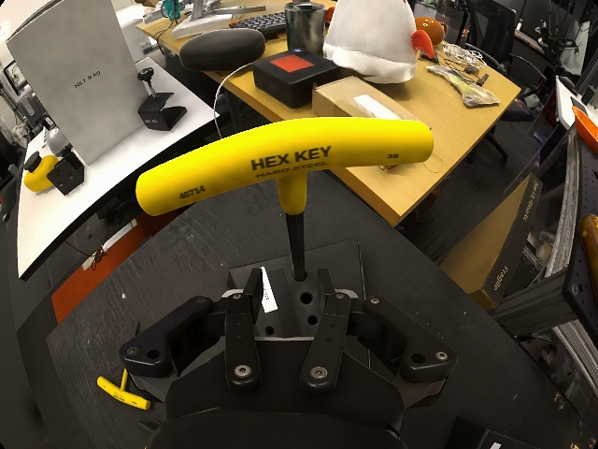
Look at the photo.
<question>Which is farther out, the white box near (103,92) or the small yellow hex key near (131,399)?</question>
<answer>the white box</answer>
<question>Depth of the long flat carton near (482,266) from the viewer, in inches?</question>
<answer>about 15.6 in</answer>
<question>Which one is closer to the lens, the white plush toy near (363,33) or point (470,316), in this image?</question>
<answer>point (470,316)</answer>
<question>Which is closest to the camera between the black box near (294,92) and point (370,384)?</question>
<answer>point (370,384)</answer>
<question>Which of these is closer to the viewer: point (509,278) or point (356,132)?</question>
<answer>point (356,132)</answer>
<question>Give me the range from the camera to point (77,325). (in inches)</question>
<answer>about 9.4 in</answer>
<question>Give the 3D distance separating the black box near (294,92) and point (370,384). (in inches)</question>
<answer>about 15.0 in</answer>
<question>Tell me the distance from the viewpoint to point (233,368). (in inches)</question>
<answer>about 2.9 in</answer>
